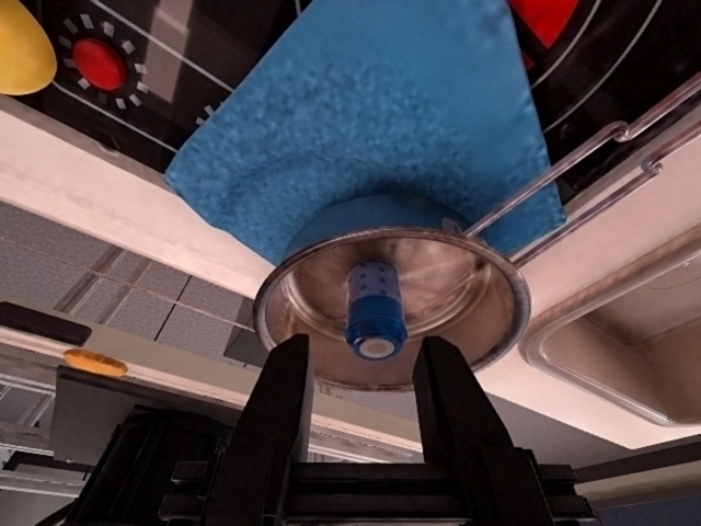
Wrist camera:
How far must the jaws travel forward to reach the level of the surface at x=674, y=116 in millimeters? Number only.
39
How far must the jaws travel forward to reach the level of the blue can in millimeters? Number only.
14
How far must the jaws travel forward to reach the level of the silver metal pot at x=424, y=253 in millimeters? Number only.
33
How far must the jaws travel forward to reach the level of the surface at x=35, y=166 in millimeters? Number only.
46
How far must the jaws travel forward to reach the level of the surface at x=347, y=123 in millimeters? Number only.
34
